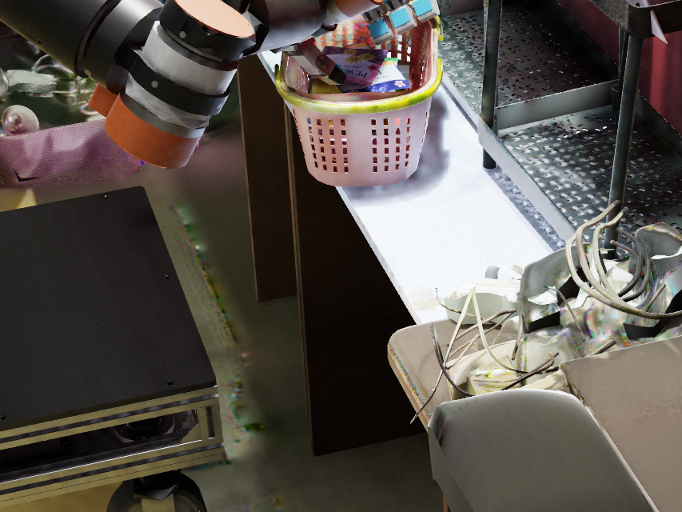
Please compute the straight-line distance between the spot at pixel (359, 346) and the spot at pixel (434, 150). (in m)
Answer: 0.59
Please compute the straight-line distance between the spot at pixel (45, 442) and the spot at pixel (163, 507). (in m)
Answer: 0.20
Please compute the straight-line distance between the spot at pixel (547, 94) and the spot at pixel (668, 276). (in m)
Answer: 0.61
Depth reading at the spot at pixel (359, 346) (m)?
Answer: 2.86
